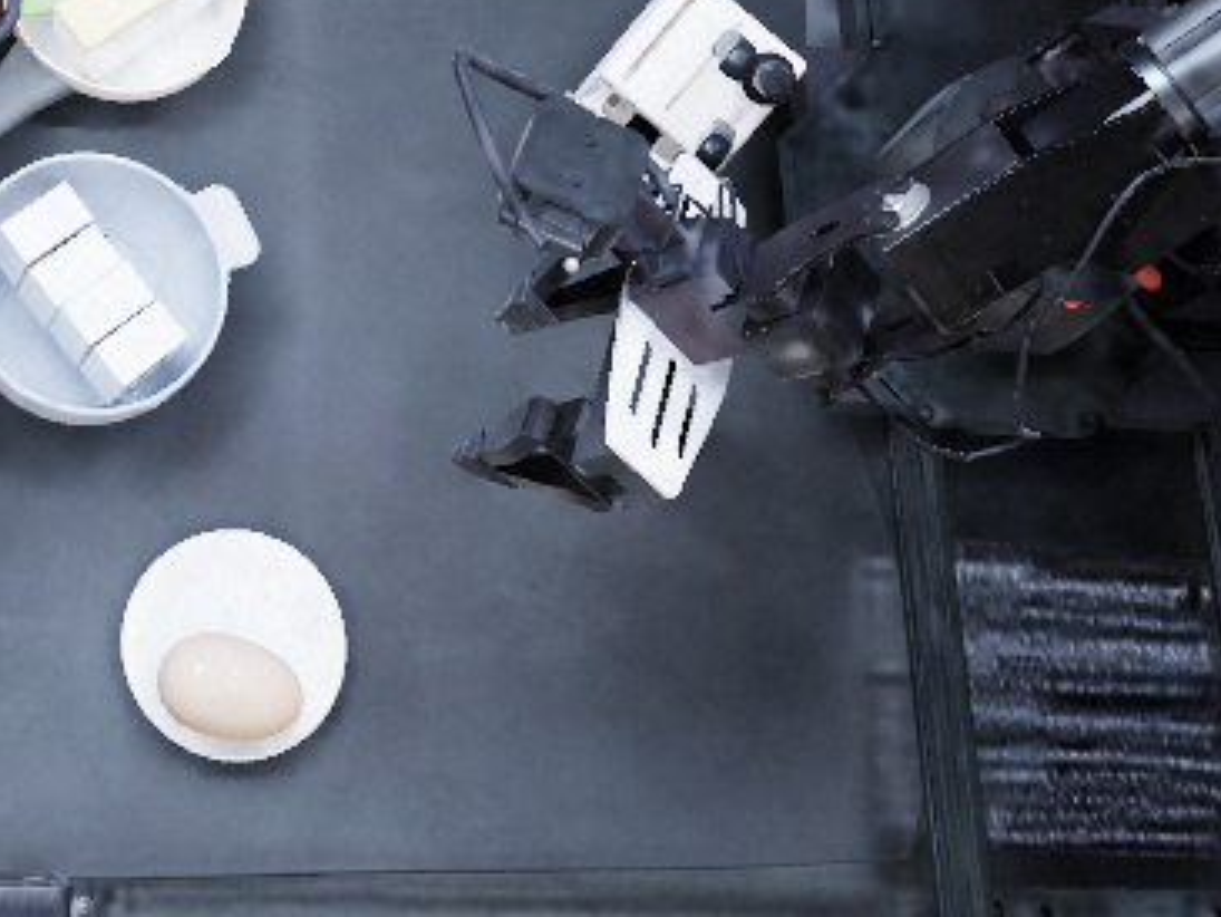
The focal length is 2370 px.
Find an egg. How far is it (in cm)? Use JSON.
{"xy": [262, 691], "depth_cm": 98.7}
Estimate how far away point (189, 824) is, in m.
1.003
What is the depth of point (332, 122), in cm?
114.5
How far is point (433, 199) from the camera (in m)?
1.142
